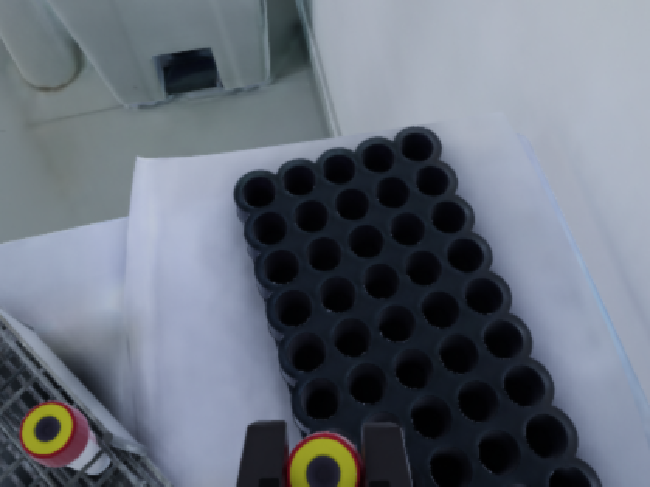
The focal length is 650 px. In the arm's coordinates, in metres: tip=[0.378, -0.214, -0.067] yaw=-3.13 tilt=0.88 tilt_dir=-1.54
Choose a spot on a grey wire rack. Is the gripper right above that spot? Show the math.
Grey wire rack: pixel (22, 337)
Going straight down, the gripper lands at: (325, 445)
Error right in the image ≈ -0.110 m
Error up in the image ≈ 0.045 m
Image right, in the arm's axes = (cos(yaw), sin(yaw)) = (cos(-3.13), sin(-3.13)) = (-1.000, -0.012)
Image up, in the arm's axes = (-sin(yaw), cos(yaw)) = (0.012, -1.000)
Move = error right × image right + error up × image up = -0.110 × (-1.000, -0.012) + 0.045 × (0.012, -1.000) = (0.111, -0.044) m
Target = tip + move = (0.378, -0.214) + (0.111, -0.044) = (0.489, -0.258) m
Length of the move = √(0.111² + (-0.044)²) = 0.119 m
Lined up (within 0.02 m)? 0.119 ≥ 0.02, so no
